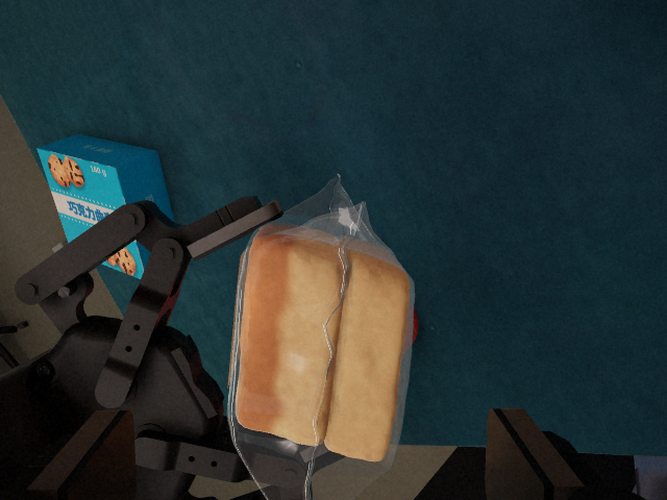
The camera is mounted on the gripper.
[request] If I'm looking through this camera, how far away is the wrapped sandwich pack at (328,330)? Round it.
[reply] ~20 centimetres
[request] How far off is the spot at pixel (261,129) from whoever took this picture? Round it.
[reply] ~62 centimetres
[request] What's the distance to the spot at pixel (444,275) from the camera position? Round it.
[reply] ~56 centimetres
